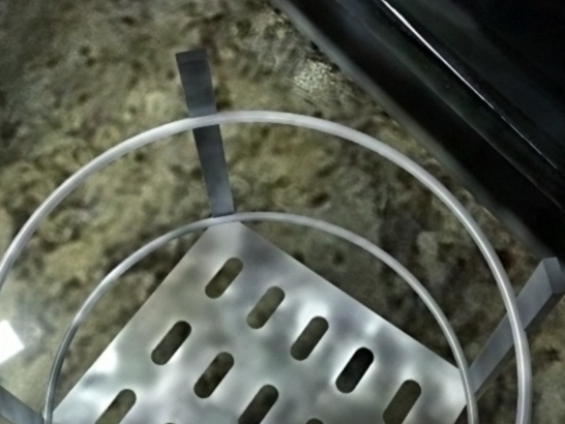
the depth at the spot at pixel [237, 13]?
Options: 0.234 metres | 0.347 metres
0.347 metres
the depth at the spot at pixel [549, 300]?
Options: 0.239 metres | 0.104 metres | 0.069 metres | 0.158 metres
0.158 metres
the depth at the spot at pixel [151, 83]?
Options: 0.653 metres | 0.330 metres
0.330 metres
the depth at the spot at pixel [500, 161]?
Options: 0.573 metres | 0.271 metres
0.271 metres
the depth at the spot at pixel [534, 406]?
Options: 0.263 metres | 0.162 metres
0.263 metres
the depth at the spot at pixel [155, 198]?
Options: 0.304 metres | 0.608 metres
0.304 metres
